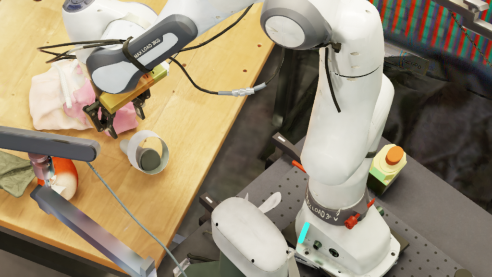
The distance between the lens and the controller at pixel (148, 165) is 2.79 m.
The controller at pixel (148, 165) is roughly 0.08 m across.
